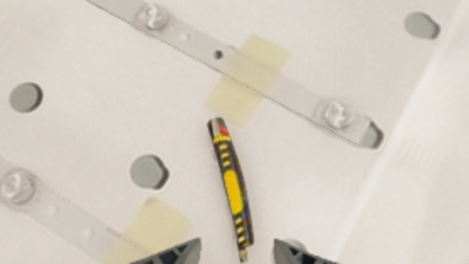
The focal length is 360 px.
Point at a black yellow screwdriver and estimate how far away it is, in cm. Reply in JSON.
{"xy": [246, 234], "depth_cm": 15.8}
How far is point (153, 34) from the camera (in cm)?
19.4
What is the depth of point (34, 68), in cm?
19.0
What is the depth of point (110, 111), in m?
0.183
